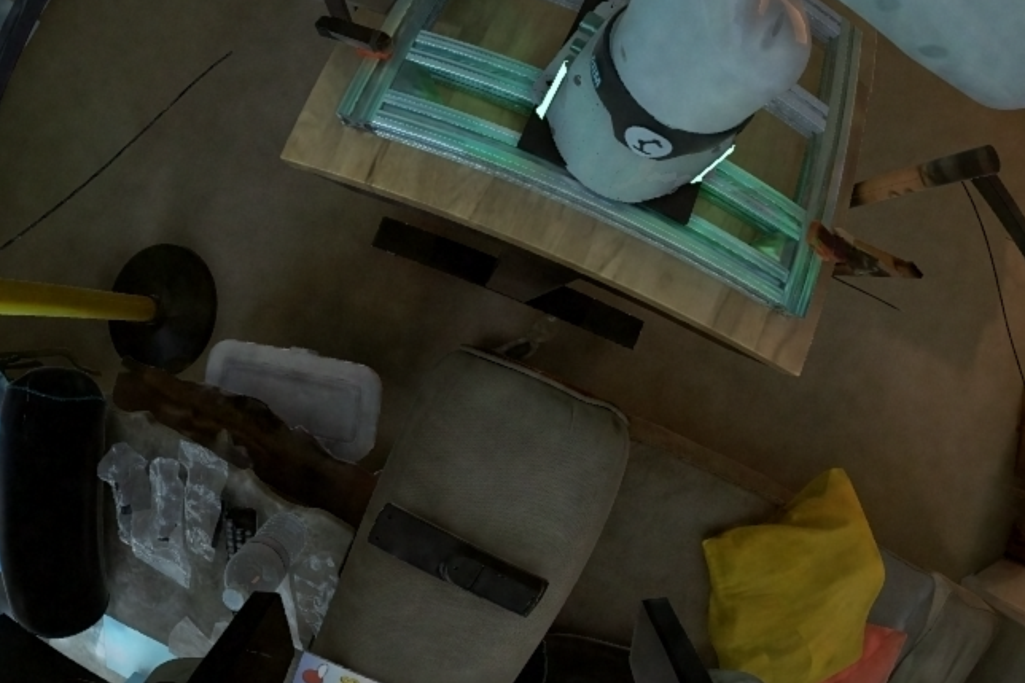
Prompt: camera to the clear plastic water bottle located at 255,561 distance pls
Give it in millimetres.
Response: 491

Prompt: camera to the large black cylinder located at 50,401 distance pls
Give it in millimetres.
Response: 470

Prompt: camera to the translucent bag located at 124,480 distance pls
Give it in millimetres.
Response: 565

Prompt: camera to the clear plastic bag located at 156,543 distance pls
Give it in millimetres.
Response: 585

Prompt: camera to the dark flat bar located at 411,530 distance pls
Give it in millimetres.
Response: 491

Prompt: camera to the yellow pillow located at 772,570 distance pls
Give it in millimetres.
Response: 738

